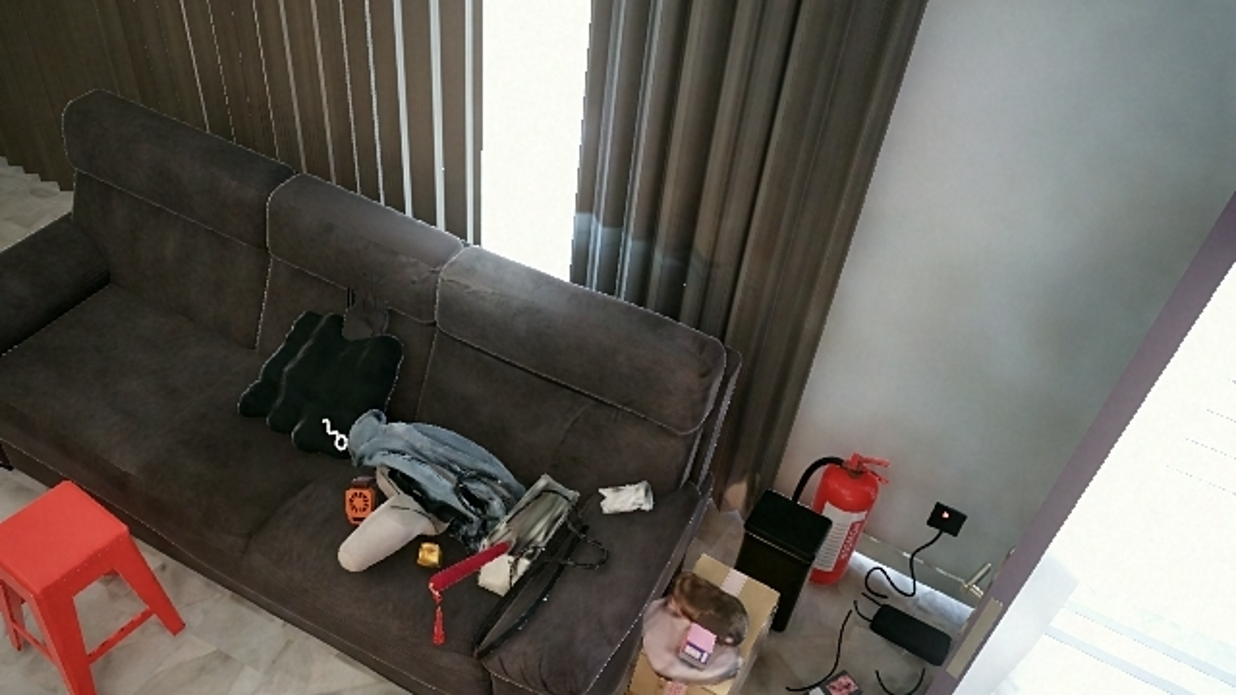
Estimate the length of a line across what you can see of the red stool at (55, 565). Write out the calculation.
Real size ≈ 41.7 cm
Endpoints: (20, 510), (110, 648)
Size in pixels = √((110 - 20)² + (648 - 510)²) = 165 px
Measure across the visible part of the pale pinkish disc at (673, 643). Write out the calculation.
Real size ≈ 23.3 cm
Endpoints: (643, 623), (726, 681)
Size in pixels = √((726 - 643)² + (681 - 623)²) = 101 px
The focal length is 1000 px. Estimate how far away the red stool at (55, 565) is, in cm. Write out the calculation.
Distance from the camera = focal length · real size / size in pixels = 1000 · 41.7 / 165 = 252.7 cm
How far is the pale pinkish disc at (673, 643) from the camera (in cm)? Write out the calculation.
Distance from the camera = focal length · real size / size in pixels = 1000 · 23.3 / 101 = 230.7 cm
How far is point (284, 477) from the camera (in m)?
2.608
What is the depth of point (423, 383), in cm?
275.6
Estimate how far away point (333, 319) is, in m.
2.766
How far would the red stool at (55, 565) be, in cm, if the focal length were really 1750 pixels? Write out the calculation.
Distance from the camera = focal length · real size / size in pixels = 1750 · 41.7 / 165 = 442.3 cm
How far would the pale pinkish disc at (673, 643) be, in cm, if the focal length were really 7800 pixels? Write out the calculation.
Distance from the camera = focal length · real size / size in pixels = 7800 · 23.3 / 101 = 1799.4 cm
